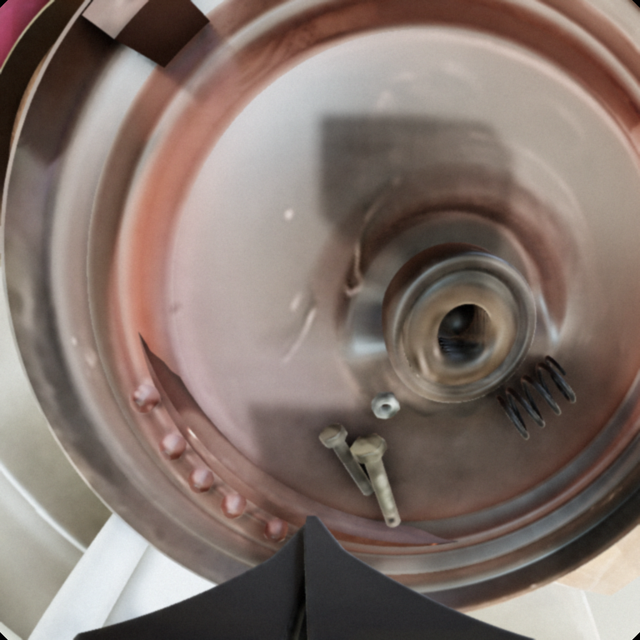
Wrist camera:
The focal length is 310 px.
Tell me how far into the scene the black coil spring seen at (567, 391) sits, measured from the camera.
around 6.3 cm

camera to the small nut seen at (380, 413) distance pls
around 8.5 cm

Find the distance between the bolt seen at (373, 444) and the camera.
around 8.7 cm

